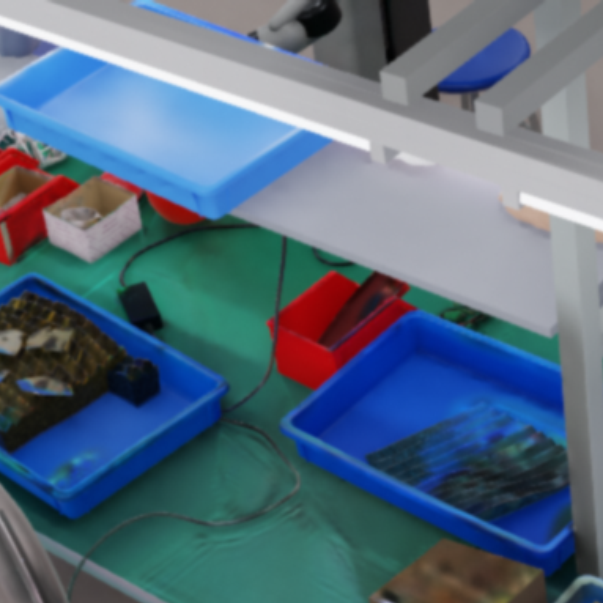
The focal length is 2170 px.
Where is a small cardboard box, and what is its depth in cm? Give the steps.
Pixel: (123, 225)
Edge pixels: (53, 245), (133, 193)
Span in pixels = √((133 − 53)² + (245 − 193)²) = 95 px
Physical span ≈ 19.4 cm
Distance = focal length × physical span ÷ span in pixels = 2170 × 19.4 ÷ 95 = 443.1 cm
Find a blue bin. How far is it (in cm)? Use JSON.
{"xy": [77, 447], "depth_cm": 382.9}
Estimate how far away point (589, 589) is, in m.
3.26
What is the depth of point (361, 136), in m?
2.67
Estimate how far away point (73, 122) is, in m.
3.79
